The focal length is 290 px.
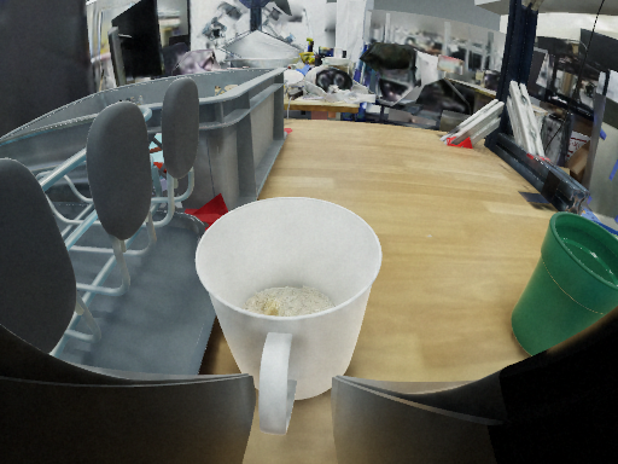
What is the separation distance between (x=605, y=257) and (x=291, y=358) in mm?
216

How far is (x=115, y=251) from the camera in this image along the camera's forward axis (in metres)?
0.10

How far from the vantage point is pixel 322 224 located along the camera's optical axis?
0.477ft

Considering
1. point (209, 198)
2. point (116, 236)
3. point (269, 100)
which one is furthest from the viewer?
point (269, 100)

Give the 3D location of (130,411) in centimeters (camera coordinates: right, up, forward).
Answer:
(-1.9, -1.9, 2.3)

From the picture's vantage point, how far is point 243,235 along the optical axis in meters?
0.14

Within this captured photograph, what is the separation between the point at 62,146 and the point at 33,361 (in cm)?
28.2

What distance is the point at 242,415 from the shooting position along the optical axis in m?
0.06

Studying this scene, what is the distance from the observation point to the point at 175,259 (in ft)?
0.63

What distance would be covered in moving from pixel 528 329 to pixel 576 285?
52 millimetres

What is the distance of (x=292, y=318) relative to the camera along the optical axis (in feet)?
0.27

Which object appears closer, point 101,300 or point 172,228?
point 101,300

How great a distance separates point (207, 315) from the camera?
154 mm

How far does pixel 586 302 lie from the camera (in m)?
0.10

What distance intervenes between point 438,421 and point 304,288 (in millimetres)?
160

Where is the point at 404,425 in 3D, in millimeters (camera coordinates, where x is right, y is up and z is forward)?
(9, -18, 22)

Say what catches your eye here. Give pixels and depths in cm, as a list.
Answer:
- white cup (315,351): 10.1 cm

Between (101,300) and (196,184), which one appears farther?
(196,184)
